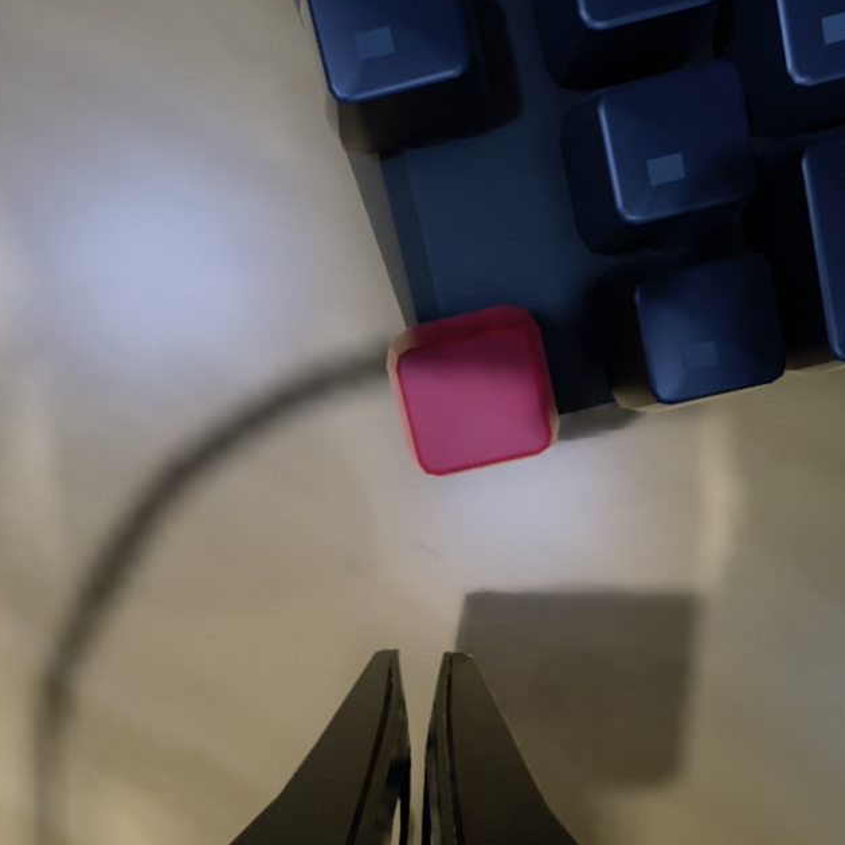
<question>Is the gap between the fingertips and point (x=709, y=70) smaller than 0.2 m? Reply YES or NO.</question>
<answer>YES</answer>
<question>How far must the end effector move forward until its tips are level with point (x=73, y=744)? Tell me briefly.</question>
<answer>0.021 m or so.</answer>
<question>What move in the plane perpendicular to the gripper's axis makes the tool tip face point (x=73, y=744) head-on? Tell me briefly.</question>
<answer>The offset is 0.064 m left and 0.034 m down.</answer>
